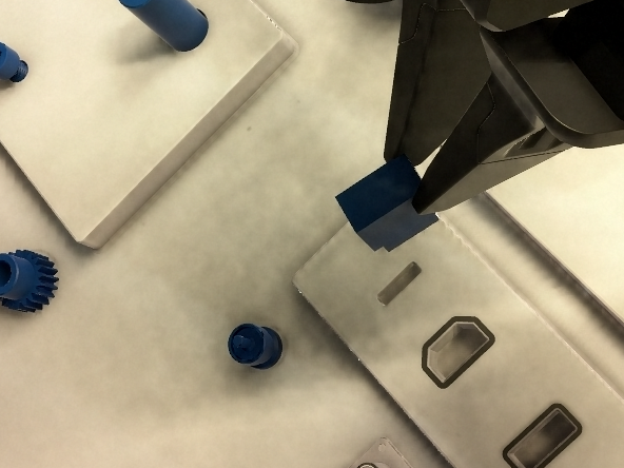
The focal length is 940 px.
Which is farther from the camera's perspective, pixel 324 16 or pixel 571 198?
pixel 324 16

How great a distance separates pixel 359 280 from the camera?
304mm

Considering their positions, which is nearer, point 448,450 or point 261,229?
point 448,450

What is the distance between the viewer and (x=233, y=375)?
320mm

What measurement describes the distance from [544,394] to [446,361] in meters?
0.035

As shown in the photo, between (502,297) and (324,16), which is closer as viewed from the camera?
(502,297)

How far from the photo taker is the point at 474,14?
0.384 feet

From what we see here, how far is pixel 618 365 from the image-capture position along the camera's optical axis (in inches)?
11.04

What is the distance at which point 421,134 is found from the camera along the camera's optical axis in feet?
0.777

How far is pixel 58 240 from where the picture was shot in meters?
0.356

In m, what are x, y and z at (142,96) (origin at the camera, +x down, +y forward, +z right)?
(-0.050, 0.341, -0.061)

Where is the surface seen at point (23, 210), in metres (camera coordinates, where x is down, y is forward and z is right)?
(-0.009, 0.365, -0.112)

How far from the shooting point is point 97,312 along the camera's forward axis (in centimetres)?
34.4

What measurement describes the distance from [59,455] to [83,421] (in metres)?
0.015

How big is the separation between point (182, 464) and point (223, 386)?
30 mm

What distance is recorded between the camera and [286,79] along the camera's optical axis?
1.112ft

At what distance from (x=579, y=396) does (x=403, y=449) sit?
5.7 centimetres

